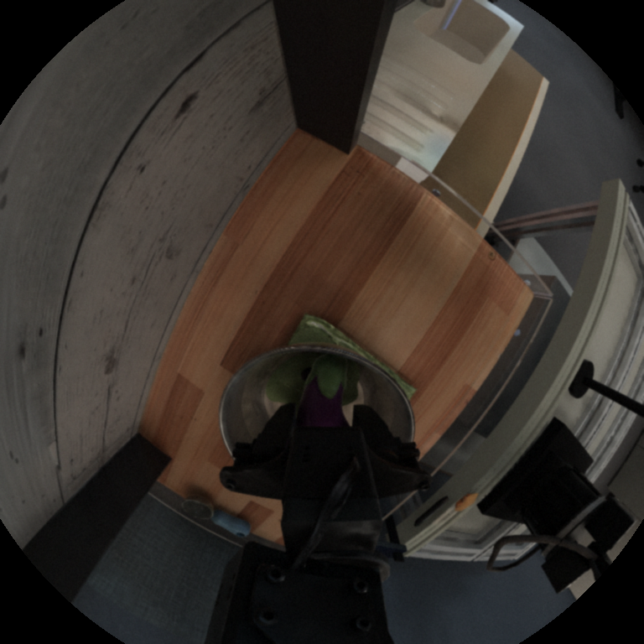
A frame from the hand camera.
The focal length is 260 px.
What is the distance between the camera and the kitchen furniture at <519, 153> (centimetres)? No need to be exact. 22cm
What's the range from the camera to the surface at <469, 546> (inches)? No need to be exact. 11in
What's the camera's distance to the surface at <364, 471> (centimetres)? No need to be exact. 7cm
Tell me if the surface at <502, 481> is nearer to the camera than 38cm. Yes
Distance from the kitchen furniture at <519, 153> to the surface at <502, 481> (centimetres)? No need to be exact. 43cm
